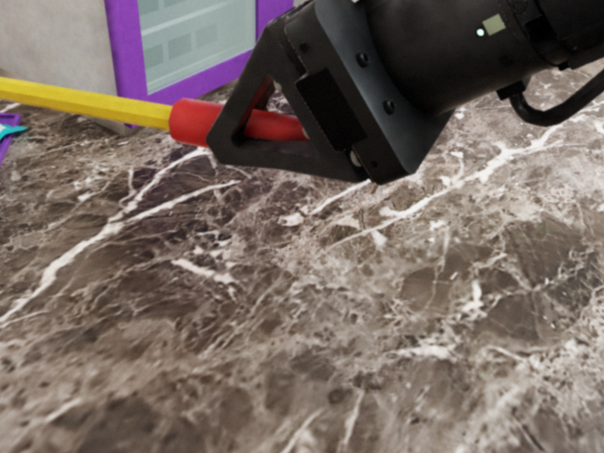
Camera-wise, the surface at (154, 210) or the surface at (435, 147), which is closer?
A) the surface at (435, 147)
B) the surface at (154, 210)
B
What's the distance to the surface at (452, 106) from the camera position?
A) 0.35 meters
B) 0.24 meters
B
When you look at this photo, can you tell me which of the two, the surface at (49, 306) or the surface at (263, 221), is positioned farther away from the camera that took it?
A) the surface at (263, 221)
B) the surface at (49, 306)
A
Is the gap between the camera and the surface at (280, 363) smaller than 0.8 meters?
A) No
B) Yes
B
How far into the scene is the surface at (68, 238), counting from the camera?
A) 0.82 meters
B) 0.28 meters
C) 0.40 meters
D) 0.57 meters
C
